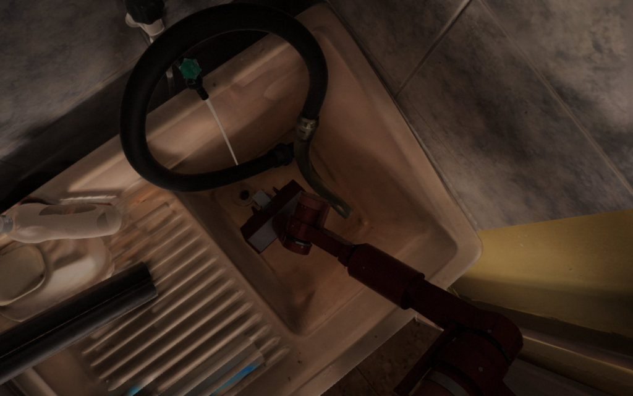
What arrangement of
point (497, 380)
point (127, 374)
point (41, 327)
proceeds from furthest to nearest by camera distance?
1. point (127, 374)
2. point (41, 327)
3. point (497, 380)

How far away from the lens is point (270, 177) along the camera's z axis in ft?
3.684

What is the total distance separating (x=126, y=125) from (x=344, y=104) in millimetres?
406

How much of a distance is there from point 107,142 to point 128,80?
153 millimetres

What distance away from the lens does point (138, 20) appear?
0.566m

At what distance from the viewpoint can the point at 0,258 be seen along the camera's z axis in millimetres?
707

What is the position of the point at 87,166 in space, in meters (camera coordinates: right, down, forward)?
(-0.357, -0.050, 0.706)

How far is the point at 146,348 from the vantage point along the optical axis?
780mm

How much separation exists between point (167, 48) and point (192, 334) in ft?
1.567

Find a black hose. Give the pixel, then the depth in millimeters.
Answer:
(152, 71), 592 millimeters

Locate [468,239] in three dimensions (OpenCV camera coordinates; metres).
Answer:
(0.277, 0.075, 0.823)

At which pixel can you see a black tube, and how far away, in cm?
(93,317), 71.9 cm

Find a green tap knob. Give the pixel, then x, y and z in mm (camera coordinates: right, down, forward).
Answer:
[190,66], at (-162, -168, 579)

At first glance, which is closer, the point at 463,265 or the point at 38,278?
the point at 38,278

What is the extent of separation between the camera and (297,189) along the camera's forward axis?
94.2cm

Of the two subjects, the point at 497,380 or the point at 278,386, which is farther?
the point at 278,386

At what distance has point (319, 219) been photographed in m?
0.778

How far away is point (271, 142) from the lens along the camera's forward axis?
1091 mm

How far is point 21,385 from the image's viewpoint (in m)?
0.695

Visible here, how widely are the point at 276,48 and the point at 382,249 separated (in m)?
0.436
